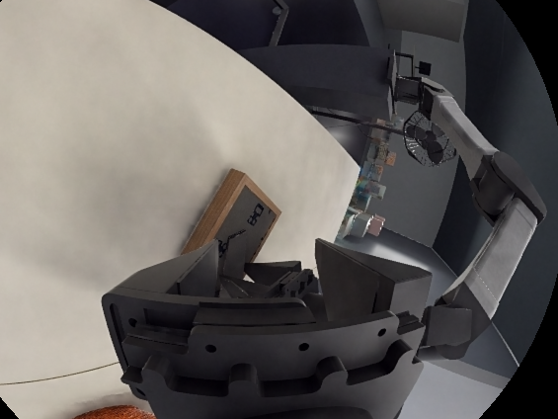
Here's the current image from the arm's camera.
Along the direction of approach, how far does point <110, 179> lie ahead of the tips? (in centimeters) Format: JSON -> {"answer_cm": 1.7}
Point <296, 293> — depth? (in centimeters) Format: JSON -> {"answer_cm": 19.9}
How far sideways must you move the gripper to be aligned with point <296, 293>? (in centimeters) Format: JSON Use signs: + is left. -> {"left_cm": -3.5}
